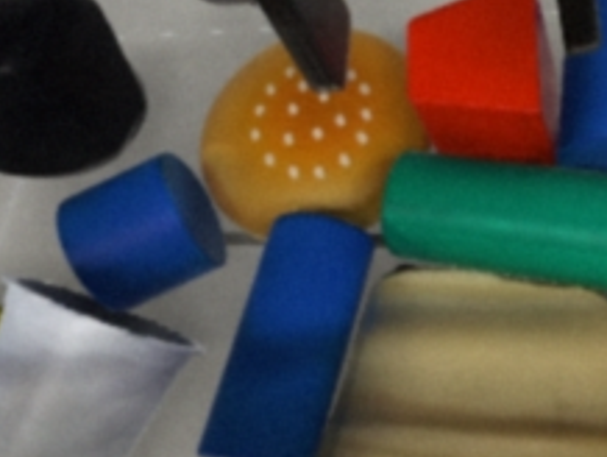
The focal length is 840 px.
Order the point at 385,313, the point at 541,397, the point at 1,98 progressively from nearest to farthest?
the point at 541,397 → the point at 385,313 → the point at 1,98

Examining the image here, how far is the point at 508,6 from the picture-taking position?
197 mm

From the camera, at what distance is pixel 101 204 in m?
0.228

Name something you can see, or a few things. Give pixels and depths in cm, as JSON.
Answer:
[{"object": "short blue cylinder", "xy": [143, 246], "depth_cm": 22.4}]

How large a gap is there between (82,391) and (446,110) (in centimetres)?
10.5

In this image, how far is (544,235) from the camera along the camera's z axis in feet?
0.605

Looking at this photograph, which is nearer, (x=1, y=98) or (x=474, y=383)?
(x=474, y=383)

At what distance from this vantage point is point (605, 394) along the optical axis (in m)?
0.177

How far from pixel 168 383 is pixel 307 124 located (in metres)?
0.076

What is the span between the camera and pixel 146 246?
22.4 cm

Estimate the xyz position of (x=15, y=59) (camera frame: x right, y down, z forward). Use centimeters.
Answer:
(-7.1, -4.3, 23.2)

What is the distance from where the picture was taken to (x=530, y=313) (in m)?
0.192

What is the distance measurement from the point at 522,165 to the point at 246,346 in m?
0.077

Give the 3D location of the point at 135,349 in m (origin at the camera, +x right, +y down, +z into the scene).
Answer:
(-0.037, 0.028, 0.202)

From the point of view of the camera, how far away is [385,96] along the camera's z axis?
229mm

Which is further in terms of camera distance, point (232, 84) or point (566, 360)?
point (232, 84)

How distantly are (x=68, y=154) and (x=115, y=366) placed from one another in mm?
78

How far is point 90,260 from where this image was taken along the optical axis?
22.7 cm
